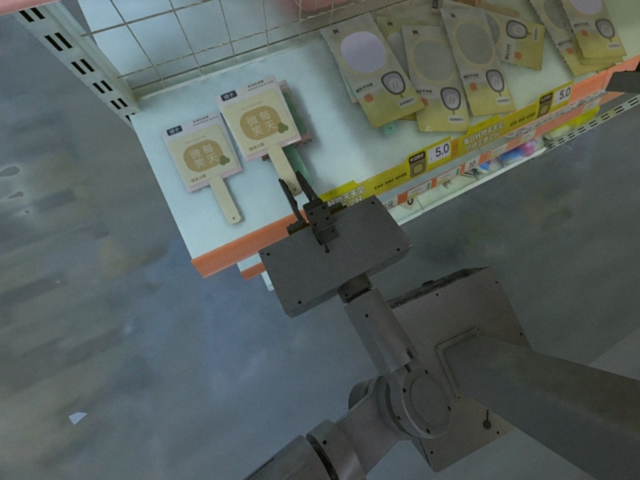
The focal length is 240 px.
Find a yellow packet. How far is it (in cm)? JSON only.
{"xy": [380, 99], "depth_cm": 43.5}
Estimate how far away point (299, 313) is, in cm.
29.2
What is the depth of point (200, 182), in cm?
38.8
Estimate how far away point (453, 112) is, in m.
0.45
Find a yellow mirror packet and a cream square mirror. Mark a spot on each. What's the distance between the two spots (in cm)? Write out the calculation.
Yellow mirror packet: at (516, 46), depth ≈ 50.1 cm
Cream square mirror: at (267, 117), depth ≈ 37.3 cm
Difference across the image ≈ 52.8 cm
Depth difference = 50.1 − 37.3 = 12.8 cm
Total distance = √(difference across the image² + depth difference²) = √(52.8² + 12.8²) = 54.3 cm
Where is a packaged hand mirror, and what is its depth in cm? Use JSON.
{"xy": [592, 33], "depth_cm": 50.6}
